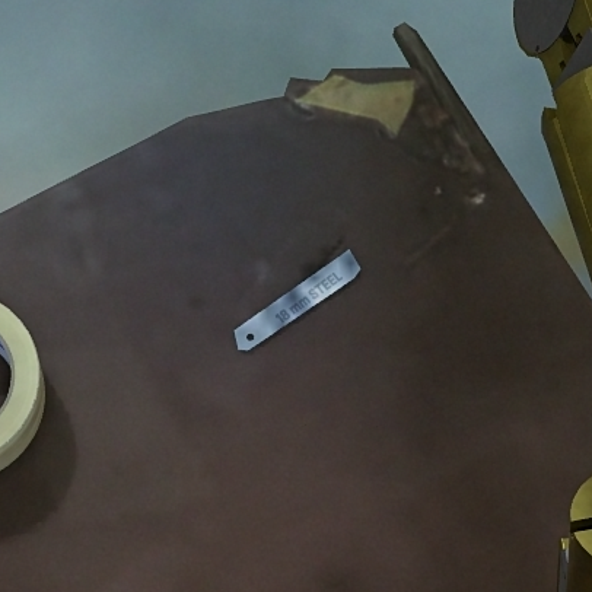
<question>Which one is more in the foreground, the flat silver strip seen at <255, 325> or the spot at <66, 34>?</question>
<answer>flat silver strip seen at <255, 325></answer>
<question>the depth at the spot at <484, 449> (mm)? Number only.</question>
<answer>1113</answer>
<question>Please report the distance between the lens and the spot at <190, 407>. I need it in mm. Number only.</question>
<answer>1110</answer>
<question>Checking: how far is the spot at <271, 423> from my camera right now (mm)? Number only.</question>
<answer>1110</answer>
